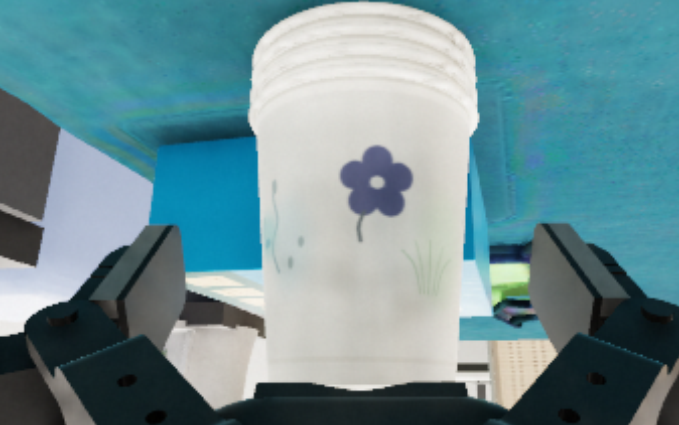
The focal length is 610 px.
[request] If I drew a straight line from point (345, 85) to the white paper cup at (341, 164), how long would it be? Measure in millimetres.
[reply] Approximately 22 mm
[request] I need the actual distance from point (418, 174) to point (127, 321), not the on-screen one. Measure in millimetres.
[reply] Approximately 82 mm
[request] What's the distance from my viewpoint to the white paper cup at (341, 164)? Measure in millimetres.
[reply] Approximately 159 mm
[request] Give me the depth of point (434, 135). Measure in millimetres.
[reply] Approximately 166 mm
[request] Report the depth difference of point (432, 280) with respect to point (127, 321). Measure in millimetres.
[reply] Approximately 44 mm
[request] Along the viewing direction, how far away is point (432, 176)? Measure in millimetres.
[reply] Approximately 163 mm
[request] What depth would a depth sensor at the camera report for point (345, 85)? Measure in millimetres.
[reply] Approximately 163 mm
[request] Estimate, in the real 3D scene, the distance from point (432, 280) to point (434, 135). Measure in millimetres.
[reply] Approximately 40 mm
